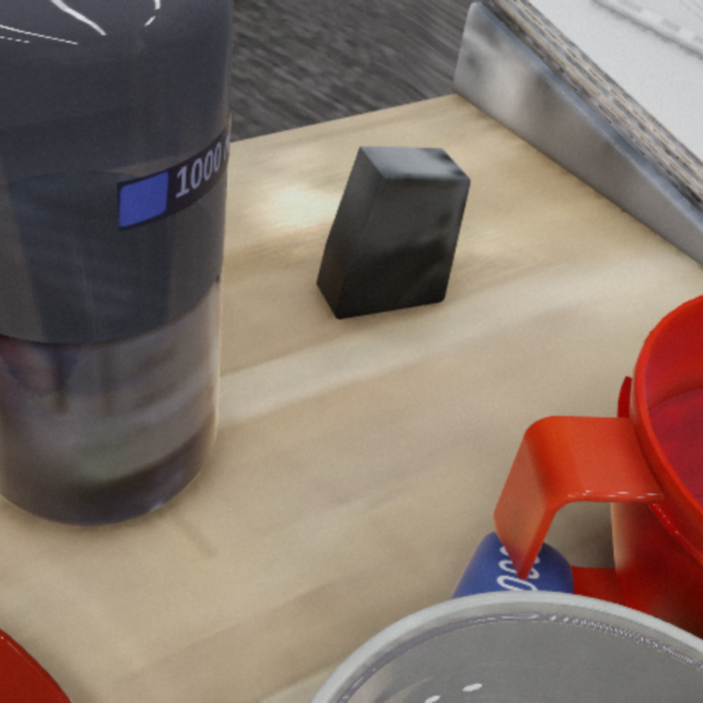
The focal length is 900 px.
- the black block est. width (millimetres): 53
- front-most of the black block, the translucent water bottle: translucent water bottle
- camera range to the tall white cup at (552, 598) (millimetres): 158
